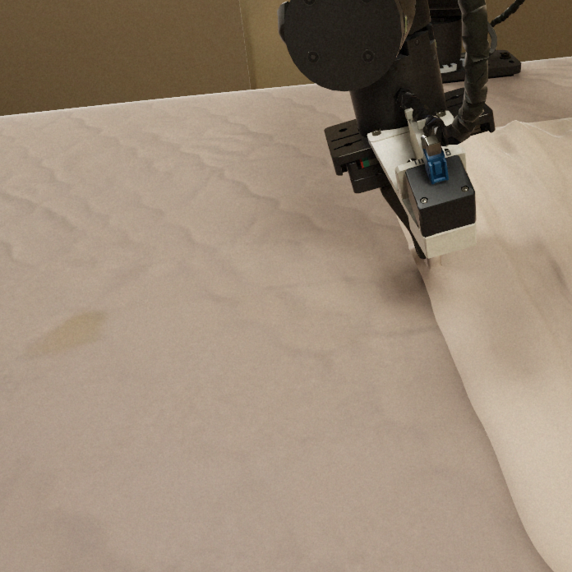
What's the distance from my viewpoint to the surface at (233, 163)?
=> 69.8 cm.
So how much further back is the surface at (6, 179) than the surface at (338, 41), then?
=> 39.8 cm.
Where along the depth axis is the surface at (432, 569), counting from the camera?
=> 30.9 cm.
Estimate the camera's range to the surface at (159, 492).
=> 36.1 cm.
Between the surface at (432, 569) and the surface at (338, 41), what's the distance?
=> 24.9 cm.
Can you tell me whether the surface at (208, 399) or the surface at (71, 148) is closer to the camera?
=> The surface at (208, 399).
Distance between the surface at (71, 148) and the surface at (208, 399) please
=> 46.8 cm.
